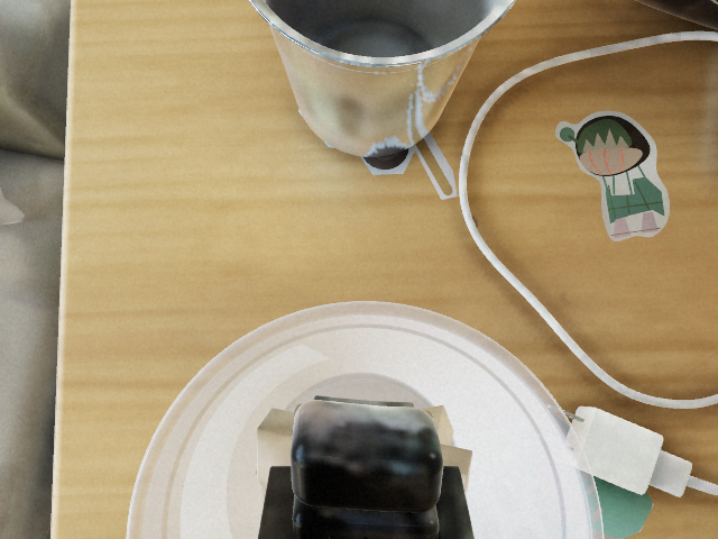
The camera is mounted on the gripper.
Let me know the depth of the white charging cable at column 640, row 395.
Roughly 0.297 meters from the viewpoint.

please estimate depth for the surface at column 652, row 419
The camera is 0.313 meters from the surface at column 652, row 419.

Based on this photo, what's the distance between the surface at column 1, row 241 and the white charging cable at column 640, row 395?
It's about 0.843 meters.

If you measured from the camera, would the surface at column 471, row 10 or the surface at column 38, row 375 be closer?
That's the surface at column 471, row 10.

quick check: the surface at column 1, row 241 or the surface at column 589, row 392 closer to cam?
The surface at column 589, row 392 is closer to the camera.

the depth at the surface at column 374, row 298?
Around 0.321 meters.

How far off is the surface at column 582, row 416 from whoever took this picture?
Roughly 0.301 meters.

